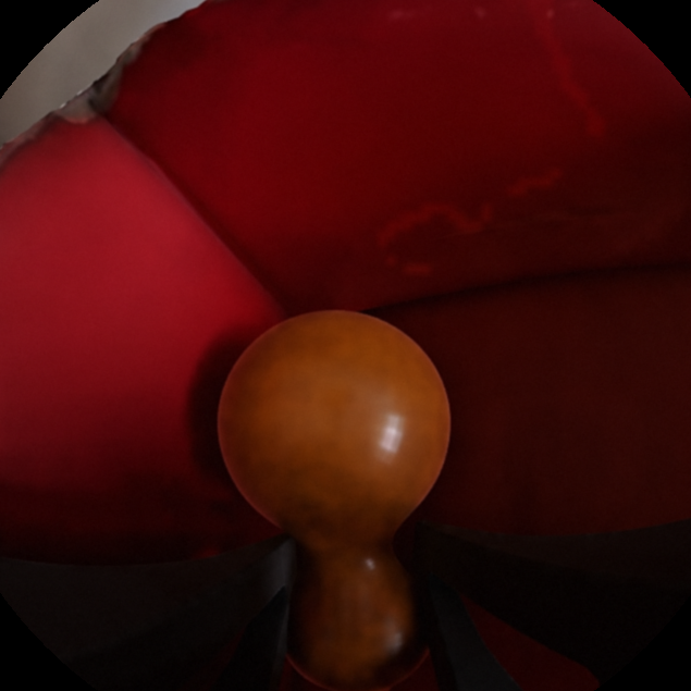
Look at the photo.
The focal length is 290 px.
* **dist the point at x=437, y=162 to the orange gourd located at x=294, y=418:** 6.7 cm.
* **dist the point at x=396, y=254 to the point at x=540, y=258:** 5.7 cm.
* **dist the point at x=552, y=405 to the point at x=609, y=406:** 2.4 cm.
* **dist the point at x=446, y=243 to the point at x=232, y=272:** 6.9 cm.
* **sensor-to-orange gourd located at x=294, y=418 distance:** 4.2 cm.
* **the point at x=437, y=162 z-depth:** 6.1 cm.
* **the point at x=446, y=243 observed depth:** 8.7 cm.
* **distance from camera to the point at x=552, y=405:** 8.0 cm.
